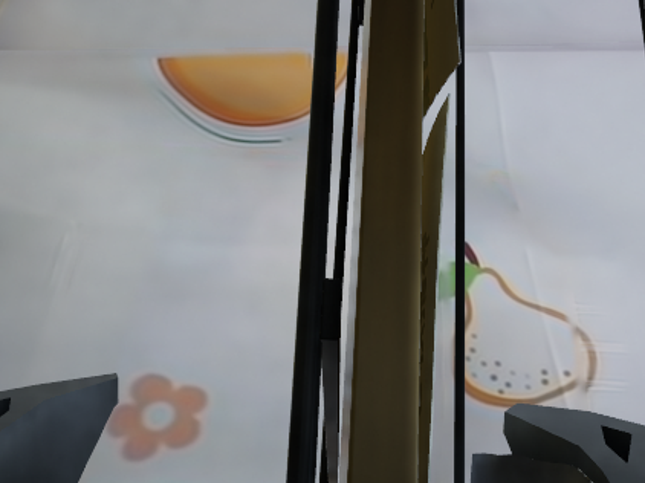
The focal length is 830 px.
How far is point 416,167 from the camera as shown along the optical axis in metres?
0.13

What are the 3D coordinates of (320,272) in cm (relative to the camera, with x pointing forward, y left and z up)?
(12.9, 0.0, -0.5)

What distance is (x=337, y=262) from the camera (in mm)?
319

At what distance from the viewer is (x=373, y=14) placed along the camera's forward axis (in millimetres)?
142

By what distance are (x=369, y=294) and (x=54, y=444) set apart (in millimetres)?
46

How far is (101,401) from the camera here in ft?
0.39

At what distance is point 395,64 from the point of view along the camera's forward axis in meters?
0.14

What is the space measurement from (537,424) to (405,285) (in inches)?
1.11

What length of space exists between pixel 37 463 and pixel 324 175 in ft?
0.20

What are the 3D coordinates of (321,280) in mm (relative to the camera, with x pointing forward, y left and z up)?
(129, 0, -6)

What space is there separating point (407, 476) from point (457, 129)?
25.5 centimetres

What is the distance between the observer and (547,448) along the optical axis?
0.10 meters

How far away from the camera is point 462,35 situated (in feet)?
1.21

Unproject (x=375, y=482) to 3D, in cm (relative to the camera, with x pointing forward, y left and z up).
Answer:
(11.1, -0.7, -3.2)

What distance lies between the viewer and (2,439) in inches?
3.59

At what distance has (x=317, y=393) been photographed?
0.400 ft
